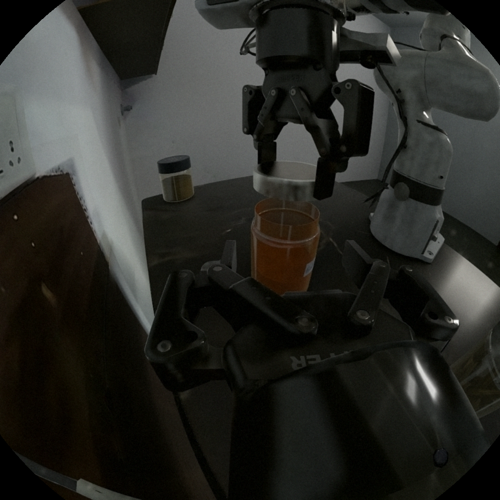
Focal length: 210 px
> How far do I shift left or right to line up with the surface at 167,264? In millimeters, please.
166 mm to the left
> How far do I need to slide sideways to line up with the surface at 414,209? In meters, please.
0.256 m to the right
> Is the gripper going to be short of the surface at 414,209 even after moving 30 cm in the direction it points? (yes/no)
No
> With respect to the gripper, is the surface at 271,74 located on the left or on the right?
Left
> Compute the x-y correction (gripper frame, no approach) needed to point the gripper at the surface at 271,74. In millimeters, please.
12 mm to the left, then 151 mm up
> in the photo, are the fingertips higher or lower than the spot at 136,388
Higher
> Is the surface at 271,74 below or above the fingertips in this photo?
Above
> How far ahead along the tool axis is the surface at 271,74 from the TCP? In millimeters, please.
56 mm
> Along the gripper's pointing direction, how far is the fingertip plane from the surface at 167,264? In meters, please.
0.127 m
